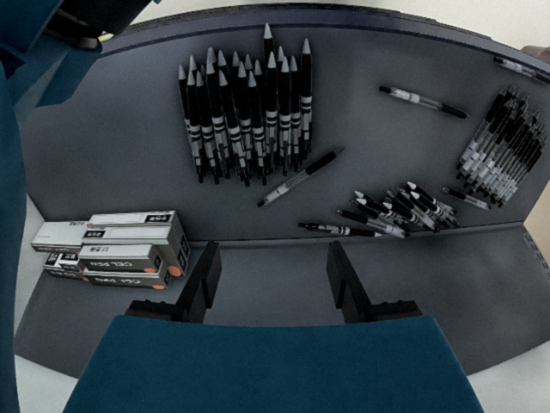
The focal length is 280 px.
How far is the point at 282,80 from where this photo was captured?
249 millimetres

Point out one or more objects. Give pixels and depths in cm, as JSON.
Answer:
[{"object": "black pen", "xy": [432, 207], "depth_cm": 35.5}, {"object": "pen box", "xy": [99, 235], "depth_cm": 36.1}]

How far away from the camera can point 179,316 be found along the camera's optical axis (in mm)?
107

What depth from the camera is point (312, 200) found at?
1.256 ft

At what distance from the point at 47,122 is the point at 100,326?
0.31 m

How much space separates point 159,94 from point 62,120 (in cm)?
15.5

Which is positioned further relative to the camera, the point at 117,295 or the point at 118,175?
the point at 117,295

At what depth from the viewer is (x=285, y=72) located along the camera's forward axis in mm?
244

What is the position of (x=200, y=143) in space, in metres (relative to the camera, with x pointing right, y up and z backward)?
(-0.083, 0.071, -0.298)

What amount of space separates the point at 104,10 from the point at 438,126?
0.36 m

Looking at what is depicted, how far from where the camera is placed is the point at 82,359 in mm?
299

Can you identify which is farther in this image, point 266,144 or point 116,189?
point 116,189

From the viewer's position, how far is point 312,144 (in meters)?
0.32

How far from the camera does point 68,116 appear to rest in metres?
0.28

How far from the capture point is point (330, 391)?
0.231 ft

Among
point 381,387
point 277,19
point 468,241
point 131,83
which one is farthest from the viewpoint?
point 468,241

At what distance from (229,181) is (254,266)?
14.8 cm

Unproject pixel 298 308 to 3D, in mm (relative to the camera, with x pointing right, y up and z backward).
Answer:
(33, -143, -371)
